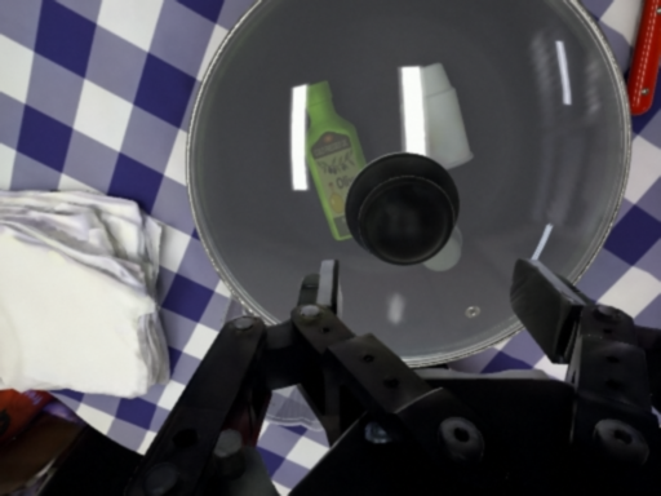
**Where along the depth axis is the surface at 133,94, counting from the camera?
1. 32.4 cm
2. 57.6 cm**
1.

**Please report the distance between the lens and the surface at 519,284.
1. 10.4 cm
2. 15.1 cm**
2.

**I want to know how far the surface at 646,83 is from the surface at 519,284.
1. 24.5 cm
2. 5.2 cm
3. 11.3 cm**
1.

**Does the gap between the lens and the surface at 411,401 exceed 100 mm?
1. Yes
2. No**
2.

